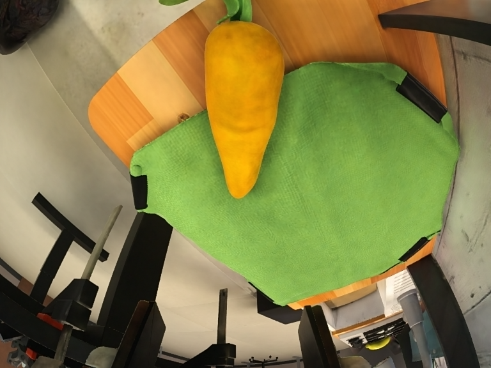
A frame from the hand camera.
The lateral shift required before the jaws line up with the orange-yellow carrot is 0.9 centimeters to the right.
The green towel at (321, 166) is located 11.0 centimeters from the end effector's fingertips.
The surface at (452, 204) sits 24.2 centimeters from the gripper's fingertips.
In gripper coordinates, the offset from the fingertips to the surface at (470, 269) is 25.6 centimeters to the right, 5.5 centimeters down and 4.0 centimeters forward.
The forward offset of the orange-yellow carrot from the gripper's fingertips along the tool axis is 2.7 centimeters.
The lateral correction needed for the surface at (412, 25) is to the right.
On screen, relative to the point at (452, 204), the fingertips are lower.
